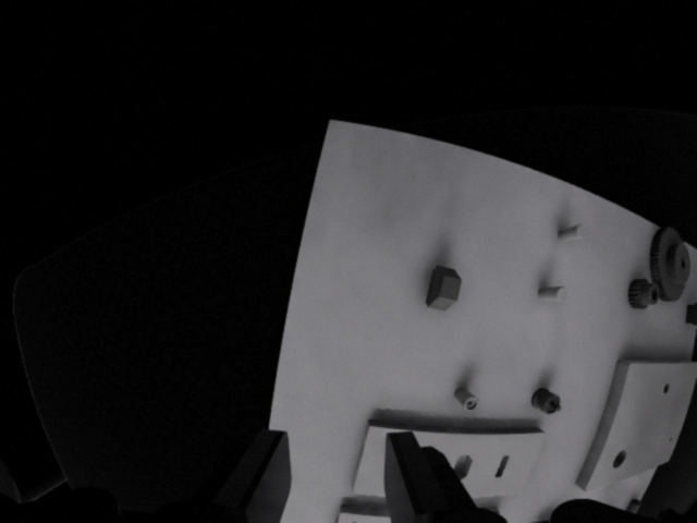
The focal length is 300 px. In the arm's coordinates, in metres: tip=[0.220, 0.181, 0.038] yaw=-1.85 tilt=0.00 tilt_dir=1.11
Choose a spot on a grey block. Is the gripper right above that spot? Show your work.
Grey block: pixel (445, 290)
Going straight down, the gripper lands at: (342, 381)
Gap right in the image ≈ 0.046 m
Gap up in the image ≈ 0.049 m
Image right, in the arm's axes = (cos(yaw), sin(yaw)) = (cos(-1.85), sin(-1.85)) = (-0.276, -0.961)
Image up, in the arm's axes = (-sin(yaw), cos(yaw)) = (0.961, -0.276)
Move = gap right × image right + gap up × image up = 0.046 × (-0.276, -0.961) + 0.049 × (0.961, -0.276) = (0.034, -0.058) m
Target = tip + move = (0.220, 0.181) + (0.034, -0.058) = (0.254, 0.123) m
Length of the move = √(0.034² + (-0.058)²) = 0.067 m
Lined up (within 0.02 m)? 0.067 ≥ 0.02, so no
